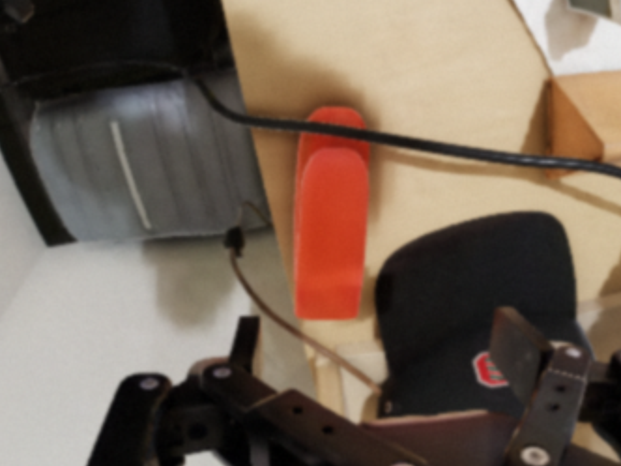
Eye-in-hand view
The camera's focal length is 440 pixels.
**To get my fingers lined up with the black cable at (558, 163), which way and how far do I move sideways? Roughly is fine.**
Centering the tool tip on the black cable at (558, 163) calls for a sideways translation of 10 cm right.

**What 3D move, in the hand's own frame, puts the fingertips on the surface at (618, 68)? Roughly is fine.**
In the tool frame, the offset from the fingertips to the surface at (618, 68) is 17 cm right, 13 cm up and 8 cm forward.

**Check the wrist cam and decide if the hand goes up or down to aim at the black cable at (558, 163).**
In the wrist camera frame, the gripper points at the black cable at (558, 163) by going up.

